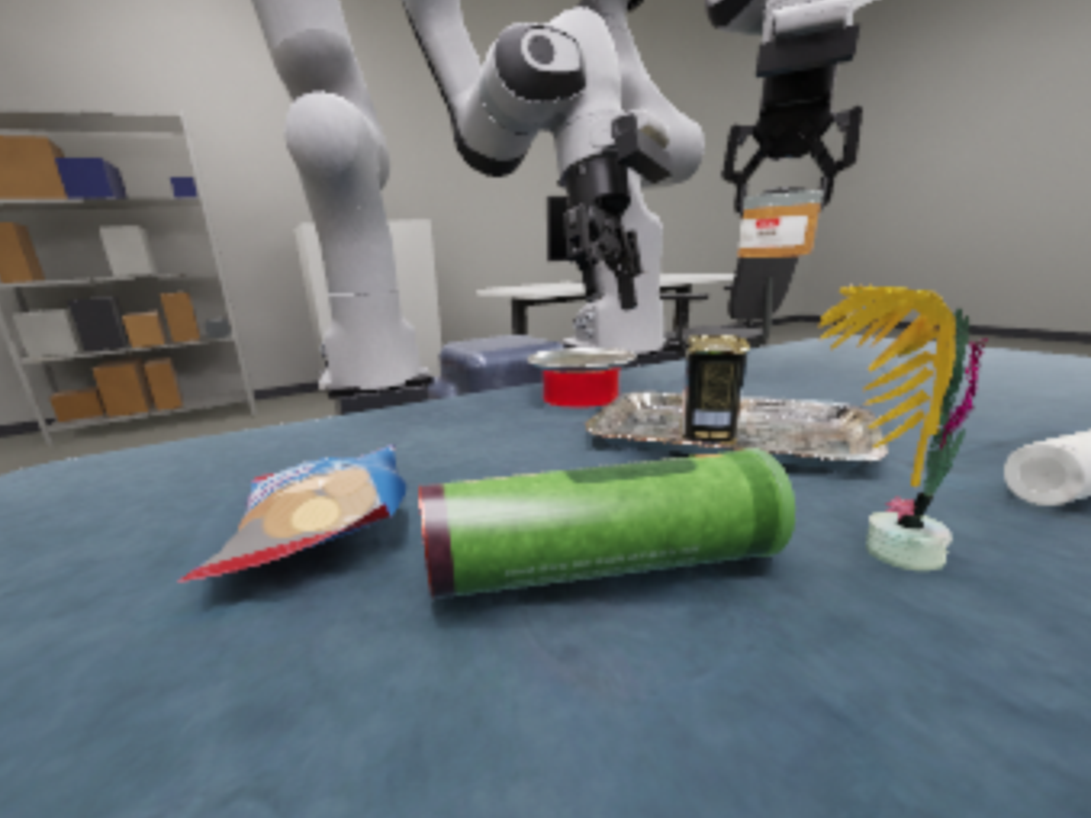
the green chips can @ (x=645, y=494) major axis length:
196 mm
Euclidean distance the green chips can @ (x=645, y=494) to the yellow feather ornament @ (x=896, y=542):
161 mm
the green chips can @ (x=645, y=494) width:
61 mm
